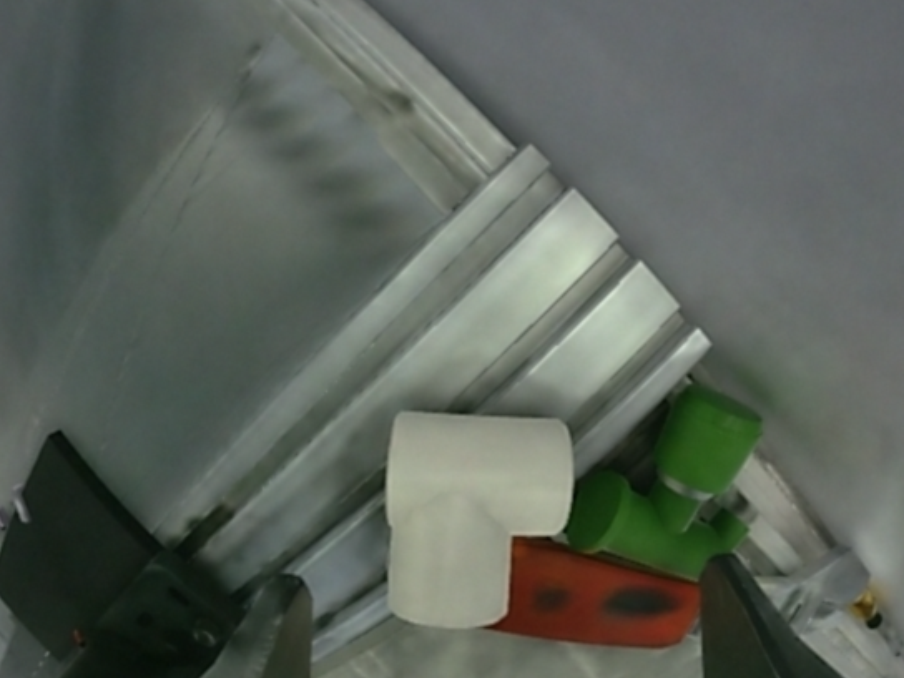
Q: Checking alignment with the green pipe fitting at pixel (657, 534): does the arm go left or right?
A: Right
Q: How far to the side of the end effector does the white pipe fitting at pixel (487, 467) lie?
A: 5 millimetres left
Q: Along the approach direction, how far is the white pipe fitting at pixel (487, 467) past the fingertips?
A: 33 millimetres
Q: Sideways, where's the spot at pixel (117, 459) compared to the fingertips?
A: 149 millimetres left
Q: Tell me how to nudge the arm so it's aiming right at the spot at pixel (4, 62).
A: 229 millimetres left, 154 millimetres up
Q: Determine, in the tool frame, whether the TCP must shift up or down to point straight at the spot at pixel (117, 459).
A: Down
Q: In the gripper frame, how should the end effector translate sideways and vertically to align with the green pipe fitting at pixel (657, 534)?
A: 54 millimetres right, 27 millimetres down
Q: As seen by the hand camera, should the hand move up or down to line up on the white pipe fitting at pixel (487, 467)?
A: Up
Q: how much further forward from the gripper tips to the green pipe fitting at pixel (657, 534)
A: 46 millimetres
